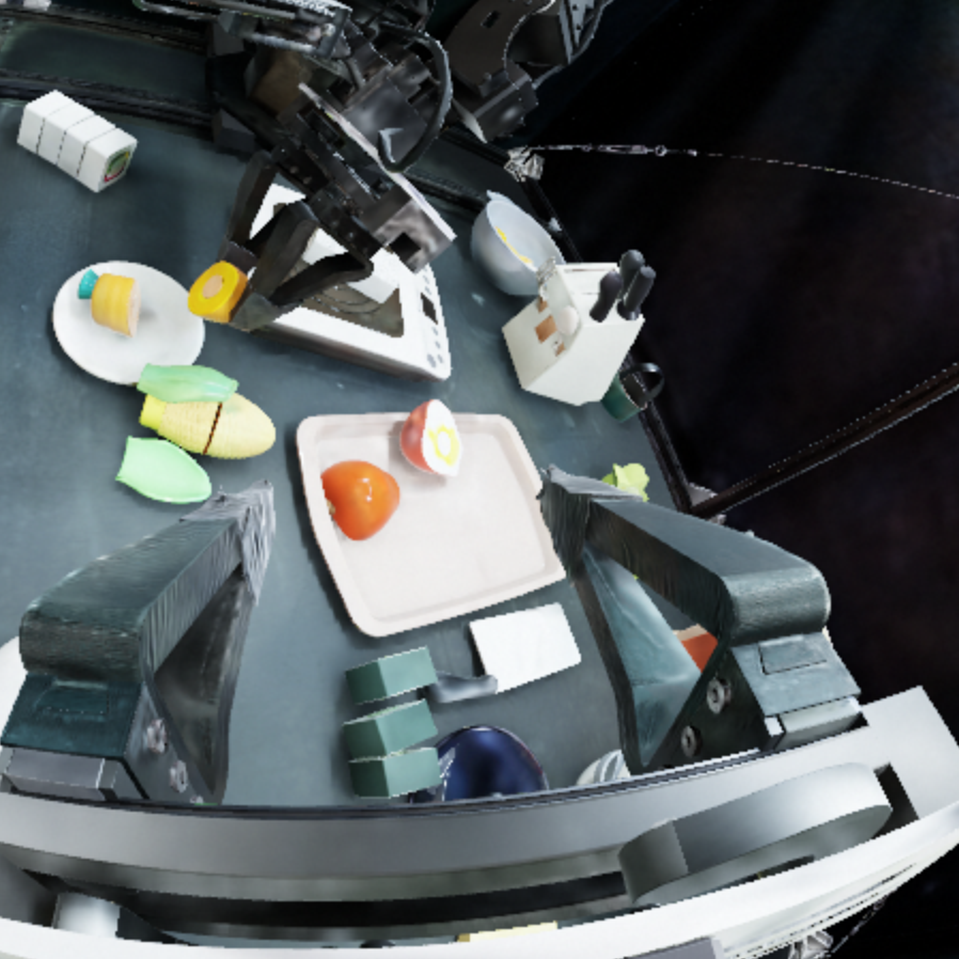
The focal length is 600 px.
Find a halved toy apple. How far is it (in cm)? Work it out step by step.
Pixel: (441, 436)
Opposite edges: (418, 408), (441, 475)
Size in the image = √((441 - 418)² + (475 - 408)²) = 71 px
True size ≈ 5.0 cm
Depth = focal length · true size / size in the image = 600 · 5.0 / 71 = 42.3 cm
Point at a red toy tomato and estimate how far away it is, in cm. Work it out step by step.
Pixel: (374, 494)
Opposite edges: (329, 465), (386, 522)
Size in the image = √((386 - 329)² + (522 - 465)²) = 81 px
True size ≈ 5.1 cm
Depth = focal length · true size / size in the image = 600 · 5.1 / 81 = 37.8 cm
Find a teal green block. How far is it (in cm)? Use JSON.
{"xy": [372, 774], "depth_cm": 29.0}
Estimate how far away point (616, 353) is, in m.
0.52
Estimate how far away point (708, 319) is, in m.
0.64
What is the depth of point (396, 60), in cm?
22.5
